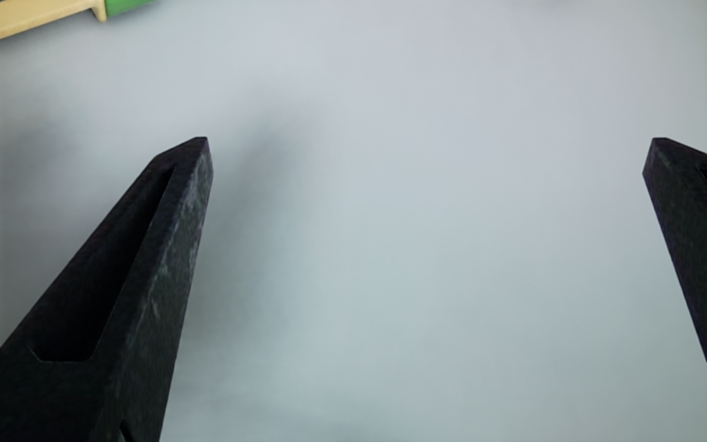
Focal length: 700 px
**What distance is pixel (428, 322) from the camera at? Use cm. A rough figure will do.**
roughly 23 centimeters

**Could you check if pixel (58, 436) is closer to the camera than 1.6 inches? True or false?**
false

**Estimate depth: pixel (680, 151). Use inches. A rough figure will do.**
roughly 5 inches

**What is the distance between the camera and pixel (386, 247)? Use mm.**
roughly 229 millimeters

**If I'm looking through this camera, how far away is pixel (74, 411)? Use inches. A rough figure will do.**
roughly 3 inches

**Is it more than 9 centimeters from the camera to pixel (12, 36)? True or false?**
true

